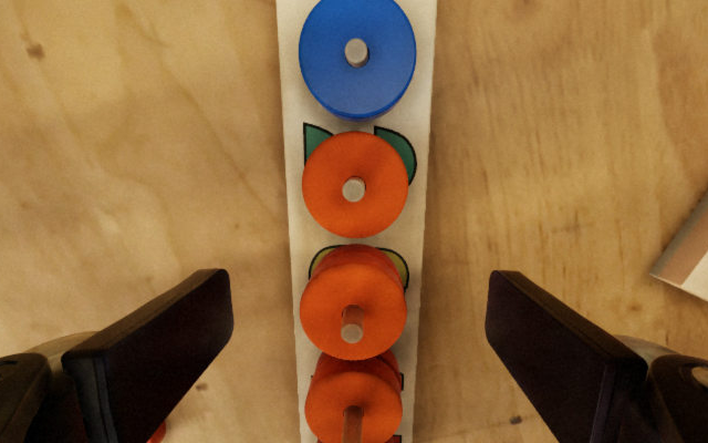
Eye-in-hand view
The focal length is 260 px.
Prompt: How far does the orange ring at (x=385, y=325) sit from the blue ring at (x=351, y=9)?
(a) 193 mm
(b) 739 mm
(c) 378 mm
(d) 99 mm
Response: (d) 99 mm

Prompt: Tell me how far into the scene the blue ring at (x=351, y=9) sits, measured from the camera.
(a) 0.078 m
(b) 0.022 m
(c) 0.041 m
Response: (a) 0.078 m

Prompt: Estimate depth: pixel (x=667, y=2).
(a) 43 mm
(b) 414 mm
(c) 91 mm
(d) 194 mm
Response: (c) 91 mm

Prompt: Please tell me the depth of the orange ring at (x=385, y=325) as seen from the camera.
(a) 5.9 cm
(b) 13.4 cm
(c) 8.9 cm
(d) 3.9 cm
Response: (c) 8.9 cm

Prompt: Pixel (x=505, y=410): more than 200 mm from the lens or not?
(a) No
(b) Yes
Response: (a) No

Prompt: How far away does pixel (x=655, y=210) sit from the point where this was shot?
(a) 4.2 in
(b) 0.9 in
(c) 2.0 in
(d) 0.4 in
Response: (a) 4.2 in

